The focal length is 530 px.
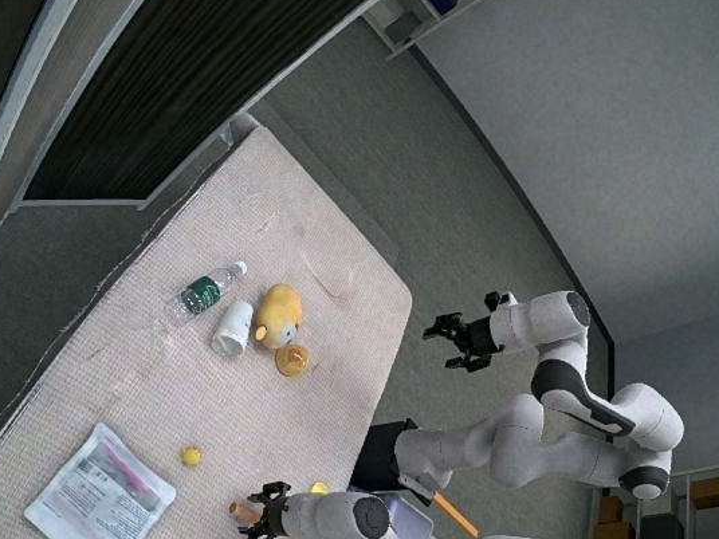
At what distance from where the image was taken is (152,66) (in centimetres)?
109.3

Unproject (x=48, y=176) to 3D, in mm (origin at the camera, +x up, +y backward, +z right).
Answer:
(290, -1380, -913)

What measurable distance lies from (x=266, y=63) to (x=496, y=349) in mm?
861

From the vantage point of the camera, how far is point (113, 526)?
0.760m

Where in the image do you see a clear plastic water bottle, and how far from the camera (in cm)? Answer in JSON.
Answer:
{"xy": [185, 303], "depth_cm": 98.1}

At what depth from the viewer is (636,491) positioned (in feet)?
3.279

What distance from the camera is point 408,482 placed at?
1354 millimetres

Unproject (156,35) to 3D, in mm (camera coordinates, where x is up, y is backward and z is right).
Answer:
(500, -994, -418)

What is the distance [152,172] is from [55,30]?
1.320 m

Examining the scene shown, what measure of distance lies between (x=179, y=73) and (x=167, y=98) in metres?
0.110

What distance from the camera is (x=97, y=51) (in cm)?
92.9

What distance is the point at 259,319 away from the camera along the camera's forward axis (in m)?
1.113

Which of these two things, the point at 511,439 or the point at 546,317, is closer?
the point at 546,317

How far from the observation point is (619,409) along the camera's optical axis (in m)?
0.919

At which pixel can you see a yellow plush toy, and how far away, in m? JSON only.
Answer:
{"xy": [285, 306], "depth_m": 1.134}

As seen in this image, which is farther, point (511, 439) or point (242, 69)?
point (242, 69)

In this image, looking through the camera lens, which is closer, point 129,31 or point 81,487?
point 81,487

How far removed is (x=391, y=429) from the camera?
4.730 ft

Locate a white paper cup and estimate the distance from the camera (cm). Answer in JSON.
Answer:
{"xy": [242, 319], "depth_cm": 107.1}

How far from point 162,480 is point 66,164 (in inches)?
38.67
